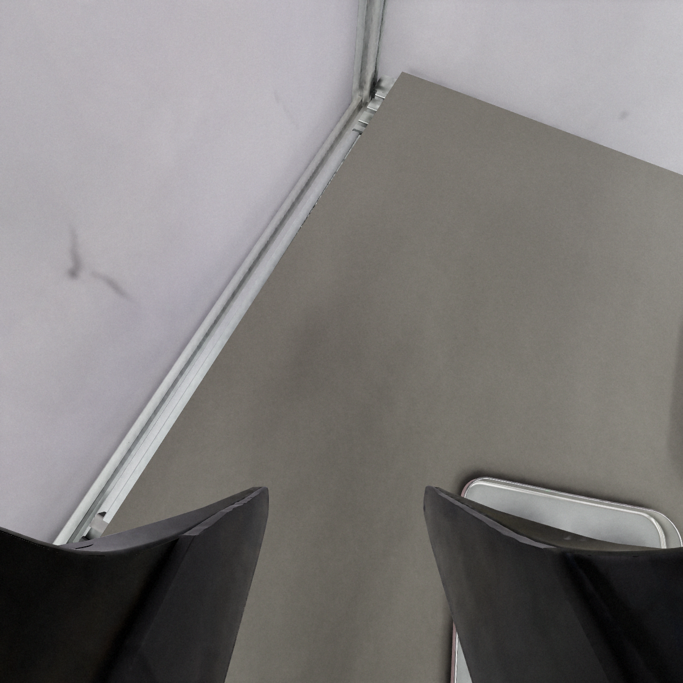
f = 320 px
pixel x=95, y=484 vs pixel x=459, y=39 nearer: pixel x=95, y=484
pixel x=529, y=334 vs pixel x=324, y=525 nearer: pixel x=324, y=525
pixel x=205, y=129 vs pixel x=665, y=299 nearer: pixel x=205, y=129
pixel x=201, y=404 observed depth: 0.296 m
